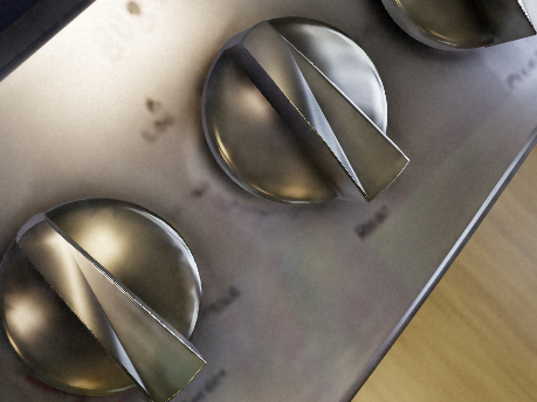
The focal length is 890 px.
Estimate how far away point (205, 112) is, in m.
0.234
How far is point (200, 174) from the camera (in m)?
0.248
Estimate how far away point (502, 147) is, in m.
0.279
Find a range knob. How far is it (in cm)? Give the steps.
Location: (107, 299)
Edge pixels: (88, 395), (122, 200)
Span in pixels = sqrt((122 - 88)**2 + (395 - 200)**2) = 198 px
Real span ~ 5.1 cm
Distance = focal length * real span / span in pixels = 890 * 5.1 / 198 = 22.9 cm
